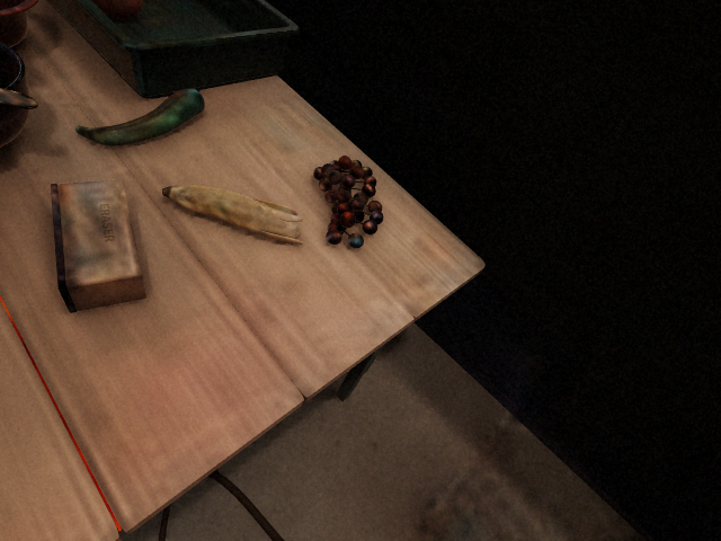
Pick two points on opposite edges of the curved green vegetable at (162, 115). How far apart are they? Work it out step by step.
Real size ≈ 14.2 cm
Edges: (91, 140), (204, 101)
Apparent size = √((204 − 91)² + (140 − 101)²) = 120 px
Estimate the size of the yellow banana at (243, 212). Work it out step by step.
Real size ≈ 14.7 cm
Edges: (162, 191), (300, 228)
Apparent size = √((300 − 162)² + (228 − 191)²) = 143 px
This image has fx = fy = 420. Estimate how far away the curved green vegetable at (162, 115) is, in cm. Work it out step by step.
Distance from the camera = focal length × real size ÷ apparent size = 420 × 14.2 ÷ 120 = 49.7 cm
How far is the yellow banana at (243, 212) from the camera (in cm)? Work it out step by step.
Distance from the camera = focal length × real size ÷ apparent size = 420 × 14.7 ÷ 143 = 43.2 cm
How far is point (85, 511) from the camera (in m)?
0.268
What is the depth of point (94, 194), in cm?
38.1
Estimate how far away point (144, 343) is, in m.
0.345
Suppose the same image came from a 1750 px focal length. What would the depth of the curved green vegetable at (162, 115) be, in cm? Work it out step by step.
Distance from the camera = focal length × real size ÷ apparent size = 1750 × 14.2 ÷ 120 = 207.1 cm
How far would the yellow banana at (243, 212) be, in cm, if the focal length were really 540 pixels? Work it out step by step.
Distance from the camera = focal length × real size ÷ apparent size = 540 × 14.7 ÷ 143 = 55.5 cm
